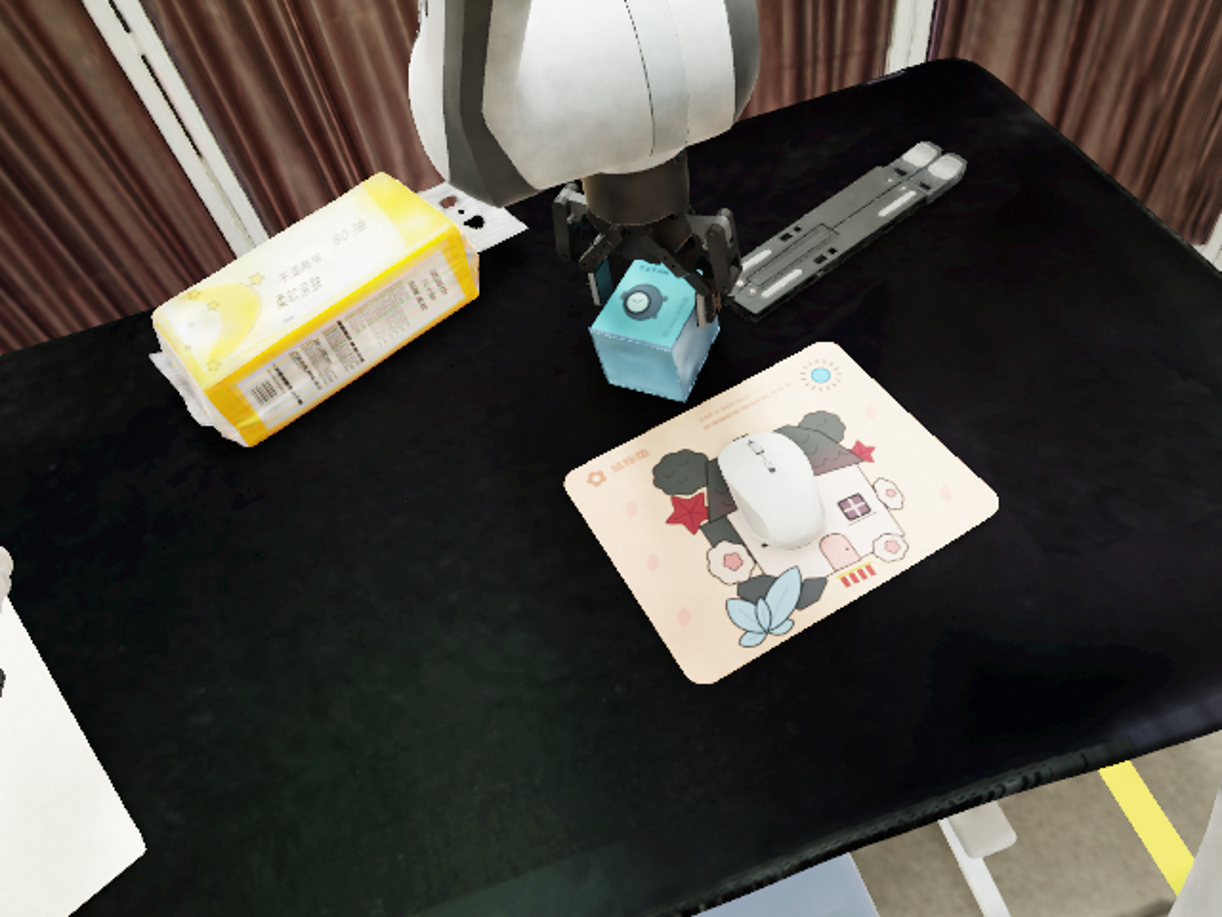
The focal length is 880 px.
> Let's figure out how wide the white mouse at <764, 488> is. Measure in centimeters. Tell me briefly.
Around 6.0 centimeters across.
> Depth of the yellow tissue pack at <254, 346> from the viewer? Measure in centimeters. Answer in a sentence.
Its depth is about 72.8 centimeters.
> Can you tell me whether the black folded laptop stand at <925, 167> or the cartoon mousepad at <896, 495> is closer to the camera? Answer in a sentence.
The cartoon mousepad is closer to the camera.
